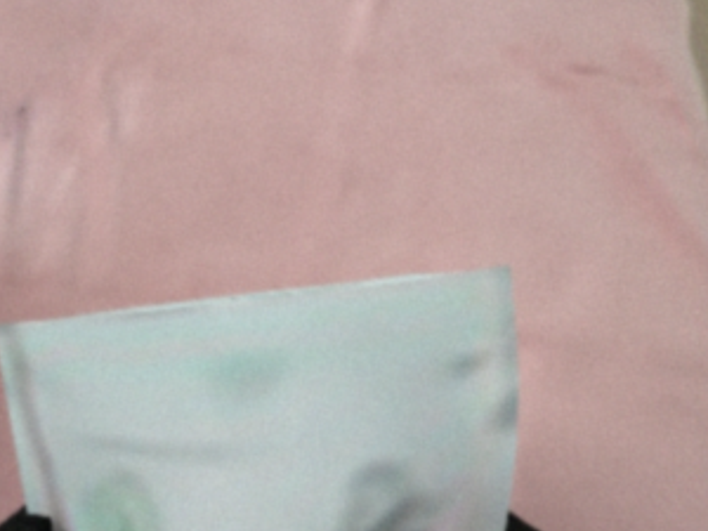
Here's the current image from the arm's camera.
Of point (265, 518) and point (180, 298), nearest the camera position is point (265, 518).
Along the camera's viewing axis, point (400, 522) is 6.3 cm out.
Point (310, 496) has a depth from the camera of 5.9 cm.
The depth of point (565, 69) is 44.9 cm.
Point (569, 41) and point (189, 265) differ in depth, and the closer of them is point (189, 265).
